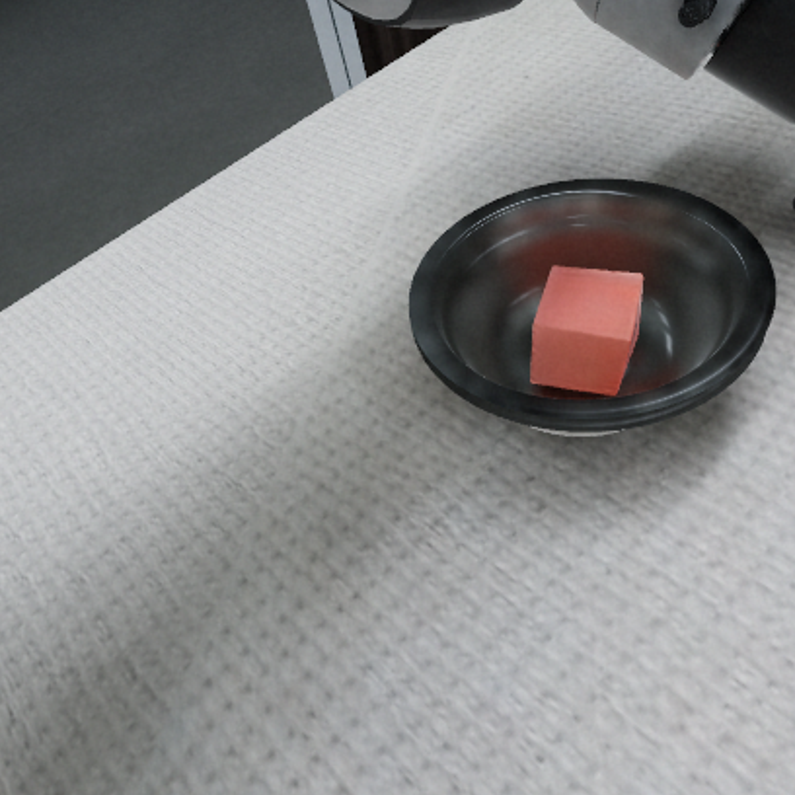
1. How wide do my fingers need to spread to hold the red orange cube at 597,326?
3.8 cm
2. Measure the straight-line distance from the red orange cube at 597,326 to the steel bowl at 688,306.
5.7 cm
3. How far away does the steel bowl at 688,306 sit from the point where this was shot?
26.0 cm
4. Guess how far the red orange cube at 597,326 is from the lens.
23.0 cm
